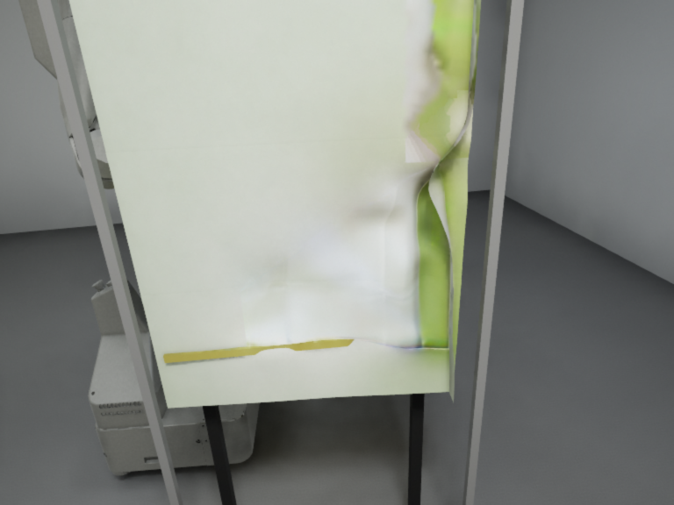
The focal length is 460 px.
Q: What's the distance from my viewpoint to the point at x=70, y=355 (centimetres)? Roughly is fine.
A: 232 cm
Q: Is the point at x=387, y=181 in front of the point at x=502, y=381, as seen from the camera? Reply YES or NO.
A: YES
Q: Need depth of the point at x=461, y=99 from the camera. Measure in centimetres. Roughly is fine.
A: 81 cm
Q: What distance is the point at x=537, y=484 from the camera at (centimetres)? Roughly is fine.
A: 151 cm
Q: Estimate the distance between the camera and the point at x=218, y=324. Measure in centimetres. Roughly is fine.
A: 99 cm
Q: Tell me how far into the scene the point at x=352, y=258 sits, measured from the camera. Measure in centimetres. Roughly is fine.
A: 95 cm
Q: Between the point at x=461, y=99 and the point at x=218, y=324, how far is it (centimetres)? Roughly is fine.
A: 67 cm
